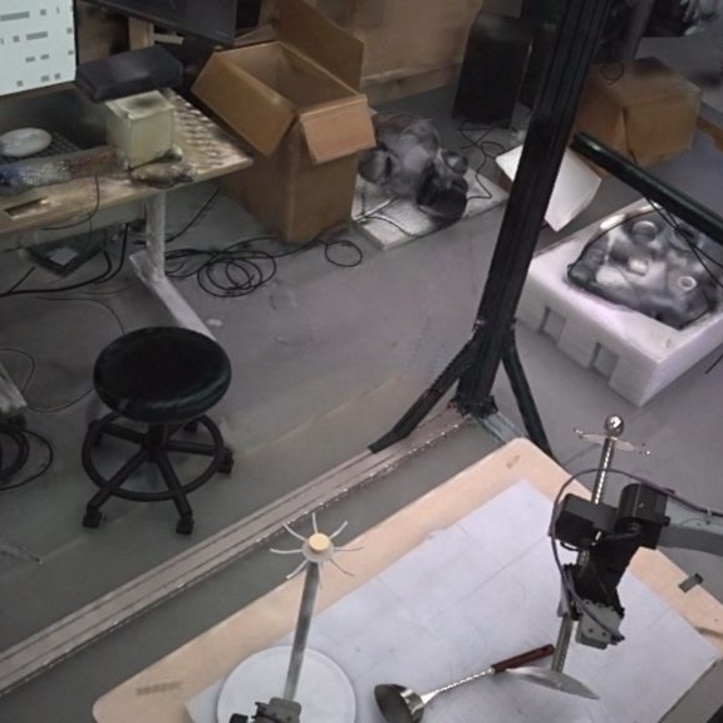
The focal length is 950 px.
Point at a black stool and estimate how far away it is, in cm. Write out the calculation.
Pixel: (148, 375)
Opposite edges: (154, 502), (167, 326)
Span in pixels = √((167 - 154)² + (502 - 326)²) = 176 px
Actual span ≈ 44.2 cm
Depth = focal length × actual span / span in pixels = 950 × 44.2 / 176 = 238.6 cm
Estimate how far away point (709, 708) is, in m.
2.357
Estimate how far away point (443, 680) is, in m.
1.548
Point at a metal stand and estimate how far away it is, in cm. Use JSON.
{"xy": [542, 674], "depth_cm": 142.6}
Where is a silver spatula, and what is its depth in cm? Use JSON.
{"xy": [396, 699], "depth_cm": 149.4}
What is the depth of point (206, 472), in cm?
244.7
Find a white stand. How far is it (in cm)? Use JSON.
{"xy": [305, 674], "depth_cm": 149.6}
